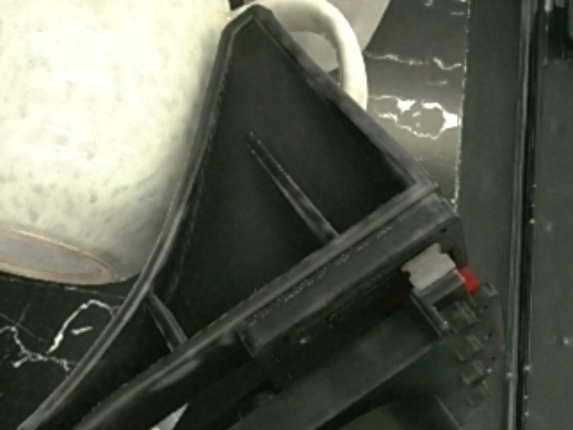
**Question:** what's the real distance the surface at (63, 173) to the surface at (129, 256)
Roughly is fine.
**Answer:** about 3 centimetres

**Question:** what's the real distance the surface at (205, 29) to the surface at (532, 233)
Roughly is fine.
**Answer:** about 40 centimetres

**Question:** what's the real distance the surface at (102, 25) to the surface at (353, 262)
Roughly is fine.
**Answer:** about 9 centimetres

